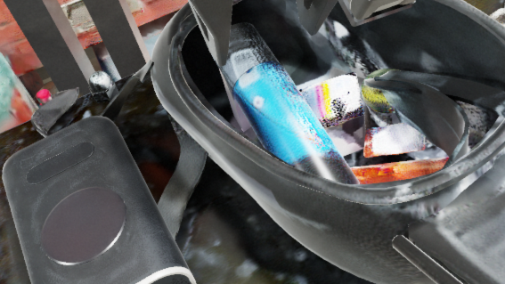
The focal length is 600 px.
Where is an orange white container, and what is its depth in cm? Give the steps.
Pixel: (393, 139)
Edge pixels: (364, 143), (423, 135)
Size in pixels = sqrt((423 - 364)**2 + (143 - 135)**2) = 60 px
Actual size ~ 3.4 cm
Depth = focal length * actual size / size in pixels = 600 * 3.4 / 60 = 34.0 cm
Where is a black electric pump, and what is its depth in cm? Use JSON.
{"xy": [61, 211], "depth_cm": 34.6}
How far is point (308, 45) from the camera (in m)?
0.430
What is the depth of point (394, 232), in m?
0.271
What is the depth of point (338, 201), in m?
0.272
